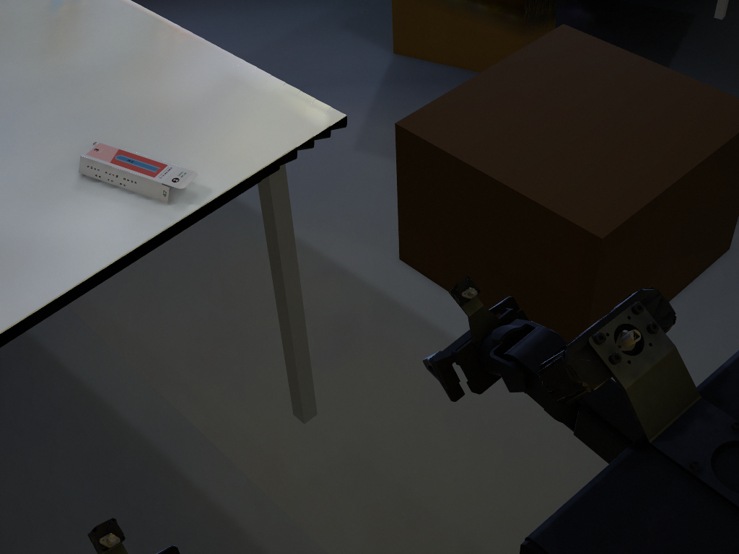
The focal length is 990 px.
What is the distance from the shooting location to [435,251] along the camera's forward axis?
247.8 centimetres

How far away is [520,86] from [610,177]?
15.97 inches

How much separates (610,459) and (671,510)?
0.542m

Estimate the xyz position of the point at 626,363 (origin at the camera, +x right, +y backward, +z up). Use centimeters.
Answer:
(15.6, -60.1, -5.3)

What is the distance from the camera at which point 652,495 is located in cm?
57.7

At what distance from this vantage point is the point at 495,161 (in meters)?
2.204

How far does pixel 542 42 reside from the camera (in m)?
2.564

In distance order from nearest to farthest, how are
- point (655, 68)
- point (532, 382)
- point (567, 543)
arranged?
1. point (567, 543)
2. point (532, 382)
3. point (655, 68)

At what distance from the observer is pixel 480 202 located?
7.339ft

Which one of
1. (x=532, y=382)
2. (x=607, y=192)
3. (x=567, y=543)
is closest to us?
(x=567, y=543)

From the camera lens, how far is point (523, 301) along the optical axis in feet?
7.577

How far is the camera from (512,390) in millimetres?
1171

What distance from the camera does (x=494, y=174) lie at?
7.119 feet

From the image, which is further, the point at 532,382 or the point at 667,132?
the point at 667,132

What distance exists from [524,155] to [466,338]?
1.068 meters

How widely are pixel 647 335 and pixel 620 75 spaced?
1950 mm

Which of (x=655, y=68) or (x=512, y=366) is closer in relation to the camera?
(x=512, y=366)

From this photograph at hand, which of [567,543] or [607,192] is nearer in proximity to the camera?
[567,543]

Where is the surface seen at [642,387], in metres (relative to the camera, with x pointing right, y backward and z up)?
(0.167, -0.601, -0.067)

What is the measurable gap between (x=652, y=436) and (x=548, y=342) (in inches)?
21.40

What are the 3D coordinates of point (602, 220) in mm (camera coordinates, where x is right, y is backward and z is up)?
(483, -2041, 117)

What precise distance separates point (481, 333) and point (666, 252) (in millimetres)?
1210

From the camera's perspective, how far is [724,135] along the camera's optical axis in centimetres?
223.6
